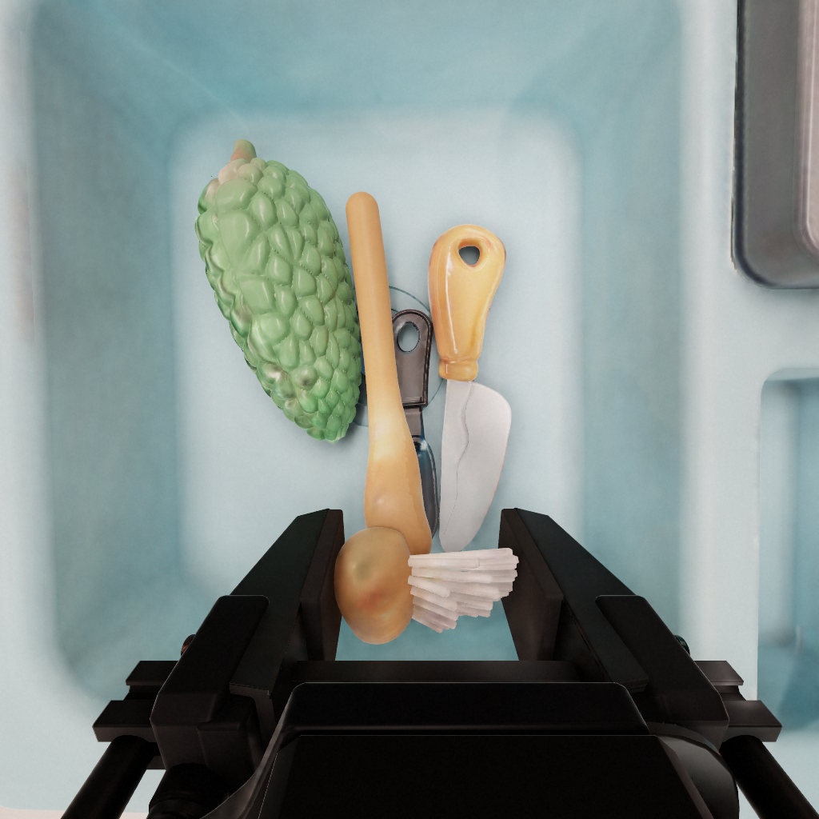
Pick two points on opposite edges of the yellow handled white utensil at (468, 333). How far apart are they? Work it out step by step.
Actual span ≈ 12.0 cm
Endpoints: (465, 224), (476, 534)
Apparent span = sqrt((476 - 465)^2 + (534 - 224)^2) = 310 px
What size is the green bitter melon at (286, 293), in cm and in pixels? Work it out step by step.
Actual span ≈ 9.9 cm
Endpoints: (233, 148), (340, 438)
Apparent span = sqrt((340 - 233)^2 + (438 - 148)^2) = 309 px
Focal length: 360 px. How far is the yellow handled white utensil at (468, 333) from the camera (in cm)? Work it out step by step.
Distance = focal length * actual span / apparent span = 360 * 12.0 / 310 = 13.9 cm
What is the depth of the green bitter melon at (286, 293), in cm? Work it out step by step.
Distance = focal length * actual span / apparent span = 360 * 9.9 / 309 = 11.5 cm
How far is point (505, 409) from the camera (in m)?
0.144
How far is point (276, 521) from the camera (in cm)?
15.3
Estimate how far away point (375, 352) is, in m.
0.108
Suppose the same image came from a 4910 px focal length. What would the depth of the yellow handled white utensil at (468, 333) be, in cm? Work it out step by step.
Distance = focal length * actual span / apparent span = 4910 * 12.0 / 310 = 190.1 cm
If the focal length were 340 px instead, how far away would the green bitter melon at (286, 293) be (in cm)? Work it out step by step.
Distance = focal length * actual span / apparent span = 340 * 9.9 / 309 = 10.9 cm
